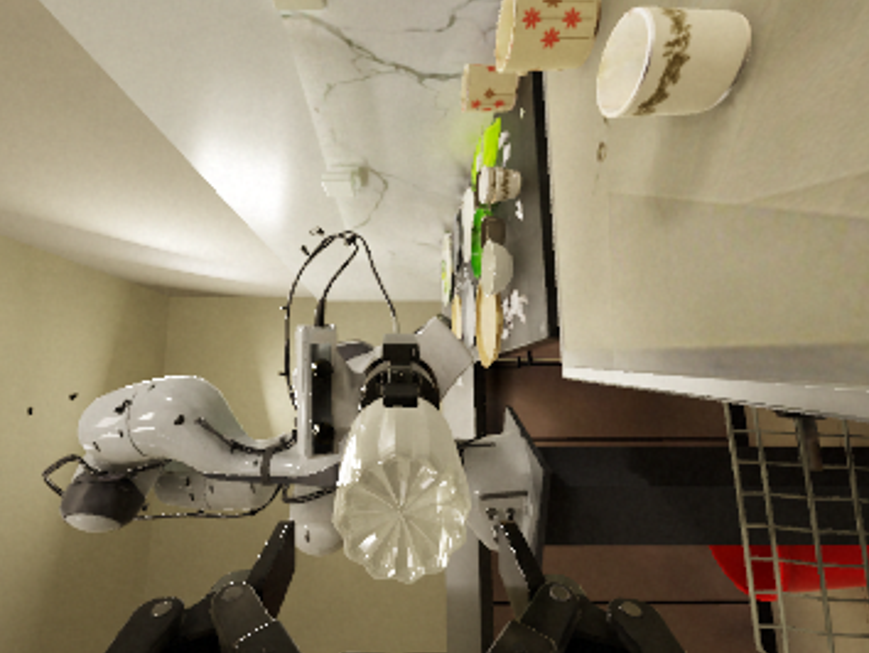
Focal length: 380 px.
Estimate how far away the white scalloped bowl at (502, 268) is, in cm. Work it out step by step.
Physical size ≈ 9.3 cm
Opposite edges: (497, 243), (497, 291)
Size in the image = 291 − 243 = 48 px
Distance from the camera = focal length × physical size ÷ size in the image = 380 × 9.3 ÷ 48 = 73.6 cm
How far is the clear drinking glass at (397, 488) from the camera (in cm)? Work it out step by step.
Physical size ≈ 6.2 cm
Opposite edges: (338, 480), (471, 499)
Size in the image = √((471 − 338)² + (499 − 480)²) = 134 px
Distance from the camera = focal length × physical size ÷ size in the image = 380 × 6.2 ÷ 134 = 17.6 cm
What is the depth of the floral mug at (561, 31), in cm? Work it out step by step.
Physical size ≈ 12.6 cm
Opposite edges: (496, 31), (598, 31)
Size in the image = 598 − 496 = 102 px
Distance from the camera = focal length × physical size ÷ size in the image = 380 × 12.6 ÷ 102 = 46.9 cm
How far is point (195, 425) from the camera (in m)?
0.49
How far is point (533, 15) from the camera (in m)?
0.42
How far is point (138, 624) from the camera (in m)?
0.10
